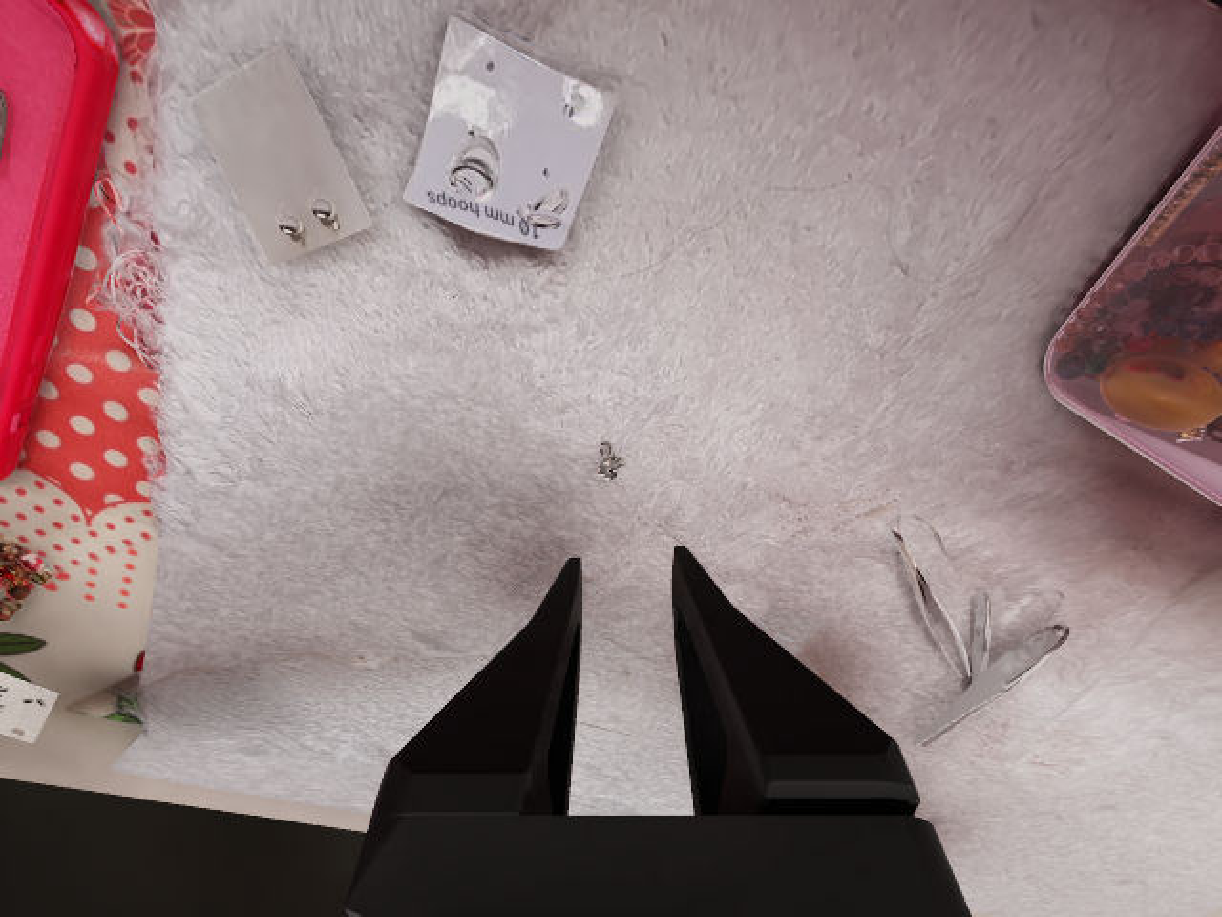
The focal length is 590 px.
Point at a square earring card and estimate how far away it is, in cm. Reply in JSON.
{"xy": [476, 148], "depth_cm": 14.2}
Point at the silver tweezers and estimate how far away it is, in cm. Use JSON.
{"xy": [1024, 656], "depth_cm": 22.9}
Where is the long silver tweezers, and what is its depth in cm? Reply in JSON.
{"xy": [919, 593], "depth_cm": 21.9}
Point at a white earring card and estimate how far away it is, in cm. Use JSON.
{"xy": [275, 165], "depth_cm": 14.1}
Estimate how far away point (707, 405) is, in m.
0.19
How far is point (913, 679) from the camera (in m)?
0.25
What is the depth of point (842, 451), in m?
0.20
